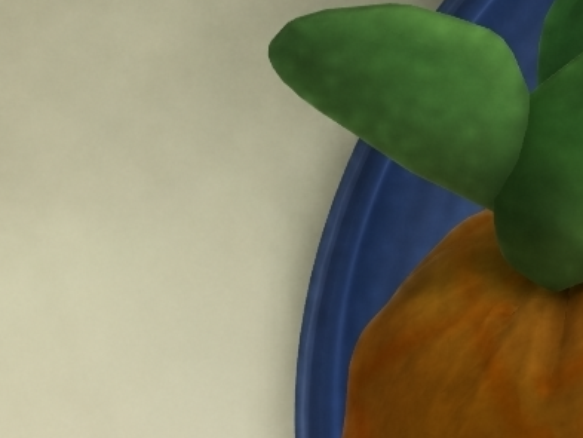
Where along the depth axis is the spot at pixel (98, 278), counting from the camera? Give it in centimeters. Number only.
26.5
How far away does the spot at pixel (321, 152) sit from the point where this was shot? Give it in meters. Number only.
0.257
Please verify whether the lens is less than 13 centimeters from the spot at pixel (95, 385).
no
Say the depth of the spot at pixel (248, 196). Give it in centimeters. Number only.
25.9
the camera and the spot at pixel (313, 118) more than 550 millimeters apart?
no
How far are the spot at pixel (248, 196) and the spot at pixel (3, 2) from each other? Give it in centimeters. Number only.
6.0
